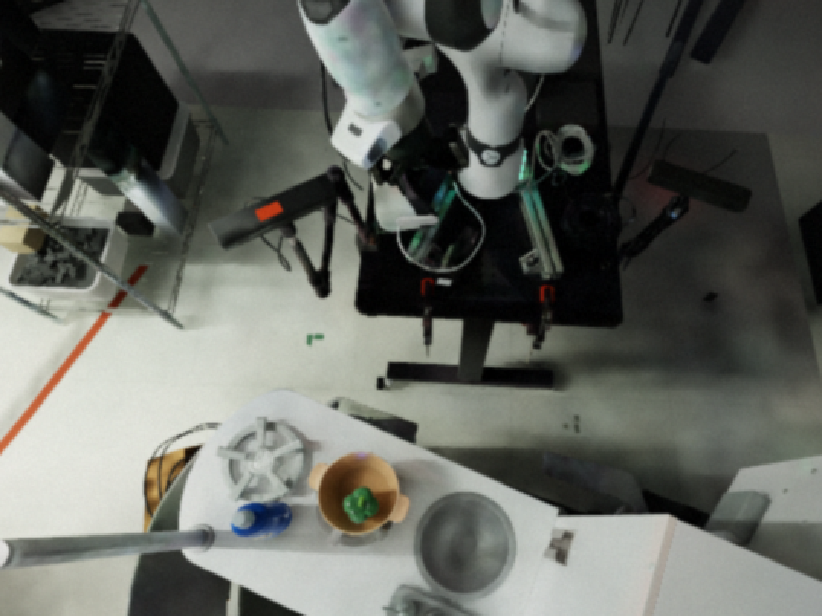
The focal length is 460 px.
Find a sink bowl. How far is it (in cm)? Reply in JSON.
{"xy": [454, 554], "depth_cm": 79.8}
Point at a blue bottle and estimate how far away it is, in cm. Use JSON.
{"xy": [278, 523], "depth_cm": 68.5}
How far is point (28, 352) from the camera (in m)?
1.737
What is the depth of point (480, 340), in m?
1.314
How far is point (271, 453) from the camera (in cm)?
75.7
